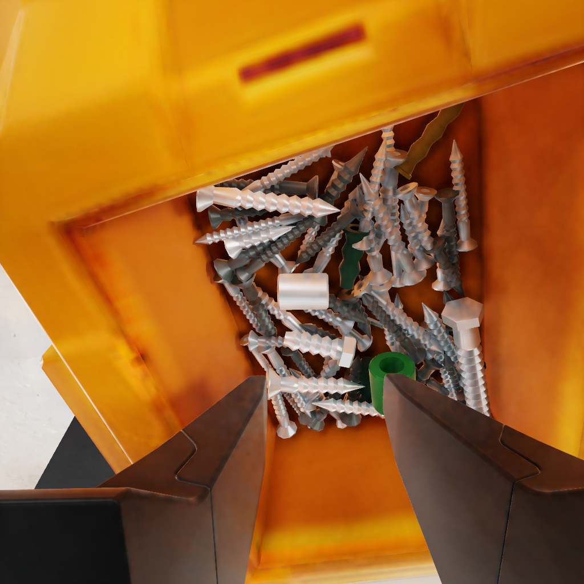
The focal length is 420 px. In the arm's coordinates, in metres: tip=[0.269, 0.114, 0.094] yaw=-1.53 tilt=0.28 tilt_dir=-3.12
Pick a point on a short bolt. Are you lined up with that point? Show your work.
Short bolt: pixel (297, 340)
Spot straight below the gripper: (316, 314)
Gap right in the image ≈ -0.007 m
Gap up in the image ≈ -0.006 m
Image right, in the arm's axes = (cos(yaw), sin(yaw)) = (cos(-1.53), sin(-1.53)) = (0.041, -0.999)
Image up, in the arm's axes = (-sin(yaw), cos(yaw)) = (0.999, 0.041)
Move = gap right × image right + gap up × image up = -0.007 × (0.041, -0.999) + (-0.006) × (0.999, 0.041) = (-0.006, 0.007) m
New position = tip + move = (0.269, 0.114) + (-0.006, 0.007) = (0.263, 0.121) m
Length of the move = √((-0.006)² + 0.007²) = 0.009 m
Lined up (within 0.02 m)? 0.009 < 0.02, so yes
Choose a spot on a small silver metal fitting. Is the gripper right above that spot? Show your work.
Small silver metal fitting: pixel (304, 284)
Spot straight below the gripper: (316, 314)
Gap right in the image ≈ -0.005 m
Gap up in the image ≈ 0.016 m
Image right, in the arm's axes = (cos(yaw), sin(yaw)) = (cos(-1.53), sin(-1.53)) = (0.041, -0.999)
Image up, in the arm's axes = (-sin(yaw), cos(yaw)) = (0.999, 0.041)
Move = gap right × image right + gap up × image up = -0.005 × (0.041, -0.999) + 0.016 × (0.999, 0.041) = (0.016, 0.006) m
New position = tip + move = (0.269, 0.114) + (0.016, 0.006) = (0.285, 0.120) m
Length of the move = √(0.016² + 0.006²) = 0.017 m
Lined up (within 0.02 m)? 0.017 < 0.02, so yes
